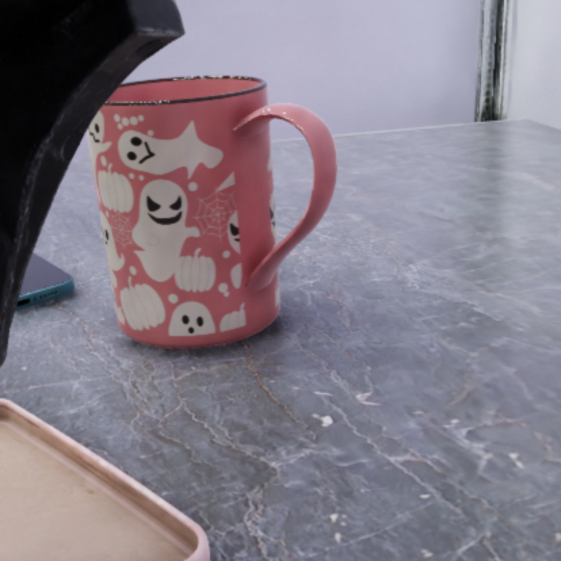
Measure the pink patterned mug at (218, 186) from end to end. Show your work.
True size ≈ 14.0 cm
Opposite edges: (201, 76), (242, 338)
Apparent size = √((242 − 201)² + (338 − 76)²) = 265 px
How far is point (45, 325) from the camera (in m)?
0.444
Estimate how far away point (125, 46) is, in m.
0.183
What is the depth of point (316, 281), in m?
0.483
